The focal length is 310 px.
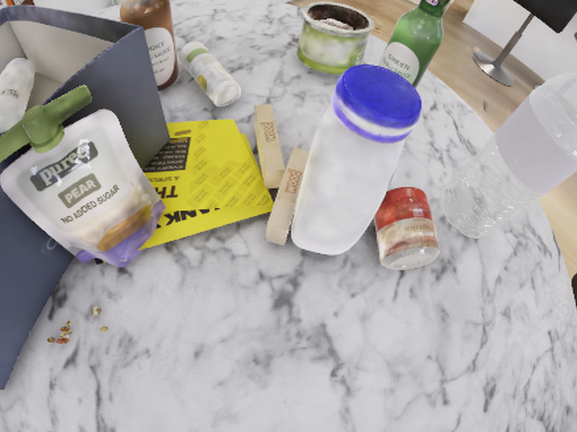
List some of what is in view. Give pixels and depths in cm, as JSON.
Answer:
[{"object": "small jar", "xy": [401, 232], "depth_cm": 20.4}, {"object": "round tub", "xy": [326, 29], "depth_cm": 28.6}, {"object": "snack pouch", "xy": [82, 206], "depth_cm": 16.0}, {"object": "white bottle", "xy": [352, 185], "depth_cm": 14.6}, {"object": "clear water bottle", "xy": [497, 190], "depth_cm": 19.7}]

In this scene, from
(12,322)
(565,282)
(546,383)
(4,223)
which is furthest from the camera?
(565,282)

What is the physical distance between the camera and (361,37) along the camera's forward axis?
0.298 m

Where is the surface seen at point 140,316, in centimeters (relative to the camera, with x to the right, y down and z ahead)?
(-10.8, 6.9, 19.9)

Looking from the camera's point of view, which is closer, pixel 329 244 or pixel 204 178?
pixel 329 244

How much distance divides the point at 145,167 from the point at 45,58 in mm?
237

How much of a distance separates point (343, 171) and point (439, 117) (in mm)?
260

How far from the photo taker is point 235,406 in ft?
0.584

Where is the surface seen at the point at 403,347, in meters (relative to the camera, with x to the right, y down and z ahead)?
(0.086, 0.097, 0.207)

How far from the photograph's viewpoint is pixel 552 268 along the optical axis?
255mm

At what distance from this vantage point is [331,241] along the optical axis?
0.186 meters

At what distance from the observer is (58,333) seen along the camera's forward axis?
18.3 centimetres

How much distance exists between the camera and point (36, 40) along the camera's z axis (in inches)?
9.67

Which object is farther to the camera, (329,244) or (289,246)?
(289,246)

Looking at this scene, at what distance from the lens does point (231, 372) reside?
0.619 ft

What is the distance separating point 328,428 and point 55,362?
0.210m

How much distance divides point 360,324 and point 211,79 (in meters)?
0.253

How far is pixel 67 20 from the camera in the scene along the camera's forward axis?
18.8 centimetres
